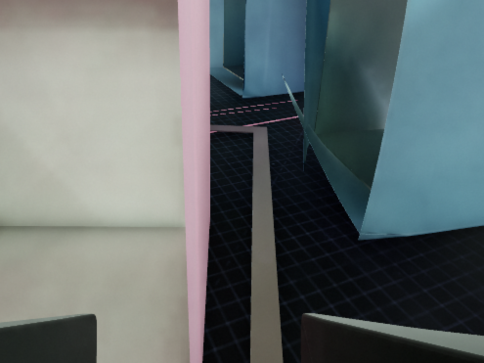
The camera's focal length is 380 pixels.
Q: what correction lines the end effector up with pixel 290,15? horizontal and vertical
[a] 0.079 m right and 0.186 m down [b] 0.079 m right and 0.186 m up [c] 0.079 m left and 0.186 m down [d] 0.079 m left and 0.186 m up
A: b
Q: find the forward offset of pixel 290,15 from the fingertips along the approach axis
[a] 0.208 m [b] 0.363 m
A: b
